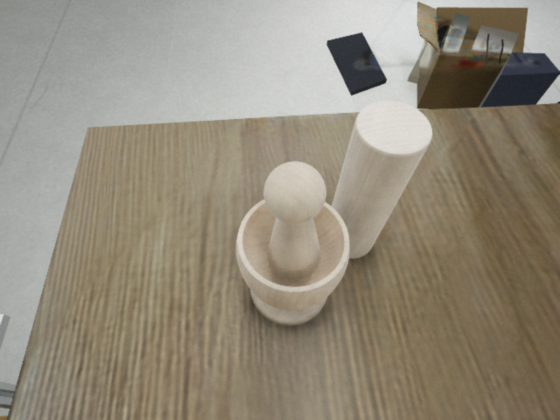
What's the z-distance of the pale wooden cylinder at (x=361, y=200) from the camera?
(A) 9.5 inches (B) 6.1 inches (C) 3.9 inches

B

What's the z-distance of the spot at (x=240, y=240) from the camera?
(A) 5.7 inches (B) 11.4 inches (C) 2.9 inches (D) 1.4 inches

A

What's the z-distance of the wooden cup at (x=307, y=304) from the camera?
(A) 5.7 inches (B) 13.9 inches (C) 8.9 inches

A

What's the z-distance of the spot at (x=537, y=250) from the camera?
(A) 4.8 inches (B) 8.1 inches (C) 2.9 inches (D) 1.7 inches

B

